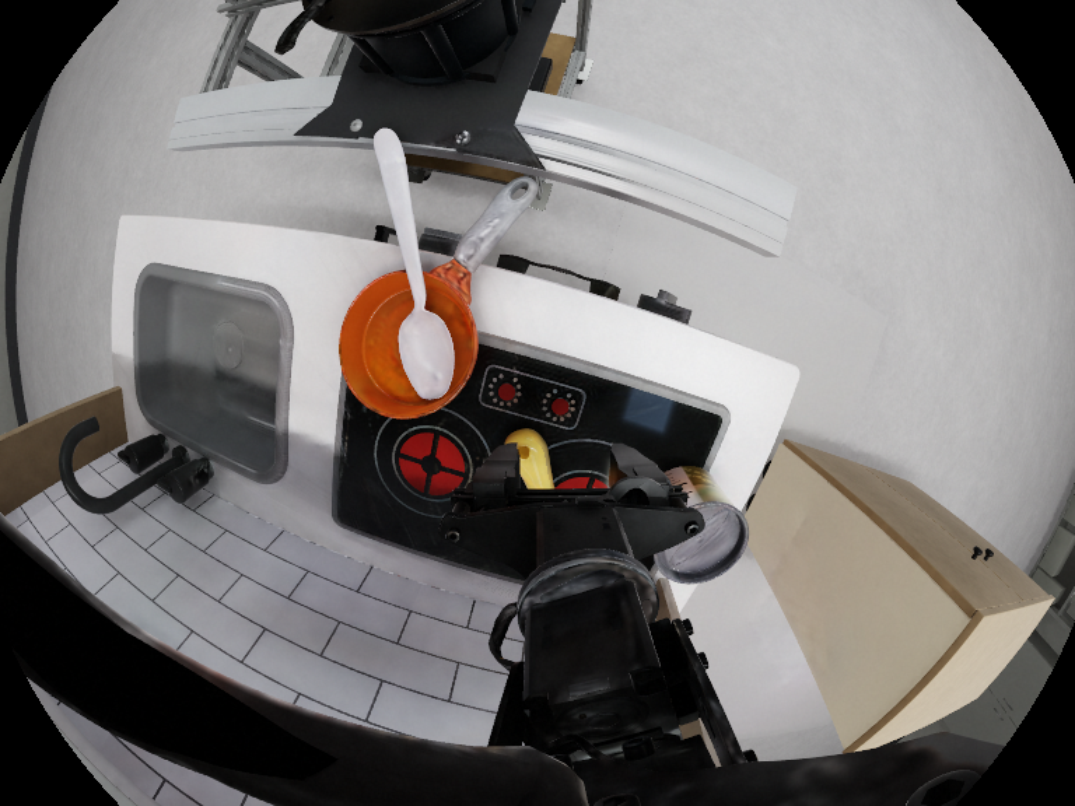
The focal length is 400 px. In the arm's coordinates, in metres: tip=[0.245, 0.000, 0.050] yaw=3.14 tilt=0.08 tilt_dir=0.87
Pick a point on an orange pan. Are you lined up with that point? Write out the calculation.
Orange pan: pixel (371, 309)
Going straight down, the gripper lands at: (562, 422)
Gap right in the picture ≈ -0.124 m
Gap up in the picture ≈ 0.078 m
Picture right, in the arm's axes = (cos(yaw), sin(yaw)) = (cos(3.14), sin(3.14)) = (-1.000, 0.002)
Picture up, in the arm's axes = (-sin(yaw), cos(yaw)) = (-0.002, -1.000)
Move = gap right × picture right + gap up × picture up = -0.124 × (-1.000, 0.002) + 0.078 × (-0.002, -1.000) = (0.124, -0.078) m
Target = tip + move = (0.245, 0.000) + (0.124, -0.078) = (0.369, -0.078) m
Length of the move = √(0.124² + (-0.078)²) = 0.146 m
Lined up (within 0.02 m)? 0.146 ≥ 0.02, so no
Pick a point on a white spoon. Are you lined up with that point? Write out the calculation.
White spoon: pixel (434, 360)
Going straight down, the gripper lands at: (562, 422)
Gap right in the picture ≈ -0.081 m
Gap up in the picture ≈ 0.044 m
Picture right, in the arm's axes = (cos(yaw), sin(yaw)) = (cos(3.14), sin(3.14)) = (-1.000, 0.002)
Picture up, in the arm's axes = (-sin(yaw), cos(yaw)) = (-0.002, -1.000)
Move = gap right × picture right + gap up × picture up = -0.081 × (-1.000, 0.002) + 0.044 × (-0.002, -1.000) = (0.081, -0.044) m
Target = tip + move = (0.245, 0.000) + (0.081, -0.044) = (0.326, -0.044) m
Length of the move = √(0.081² + (-0.044)²) = 0.092 m
Lined up (within 0.02 m)? 0.092 ≥ 0.02, so no
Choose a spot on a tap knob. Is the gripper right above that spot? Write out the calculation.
Tap knob: pixel (146, 447)
Going straight down, the gripper lands at: (562, 422)
Gap right in the picture ≈ -0.418 m
Gap up in the picture ≈ -0.031 m
Picture right, in the arm's axes = (cos(yaw), sin(yaw)) = (cos(3.14), sin(3.14)) = (-1.000, 0.002)
Picture up, in the arm's axes = (-sin(yaw), cos(yaw)) = (-0.002, -1.000)
Move = gap right × picture right + gap up × picture up = -0.418 × (-1.000, 0.002) + (-0.031) × (-0.002, -1.000) = (0.418, 0.030) m
Target = tip + move = (0.245, 0.000) + (0.418, 0.030) = (0.663, 0.030) m
Length of the move = √(0.418² + 0.030²) = 0.419 m
Lined up (within 0.02 m)? 0.419 ≥ 0.02, so no
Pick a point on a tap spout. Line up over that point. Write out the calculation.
Tap spout: pixel (146, 480)
Going straight down, the gripper lands at: (562, 422)
Gap right in the picture ≈ -0.387 m
Gap up in the picture ≈ -0.051 m
Picture right, in the arm's axes = (cos(yaw), sin(yaw)) = (cos(3.14), sin(3.14)) = (-1.000, 0.002)
Picture up, in the arm's axes = (-sin(yaw), cos(yaw)) = (-0.002, -1.000)
Move = gap right × picture right + gap up × picture up = -0.387 × (-1.000, 0.002) + (-0.051) × (-0.002, -1.000) = (0.387, 0.050) m
Target = tip + move = (0.245, 0.000) + (0.387, 0.050) = (0.632, 0.050) m
Length of the move = √(0.387² + 0.050²) = 0.390 m
Already lined up (within 0.02 m)? 0.390 ≥ 0.02, so no
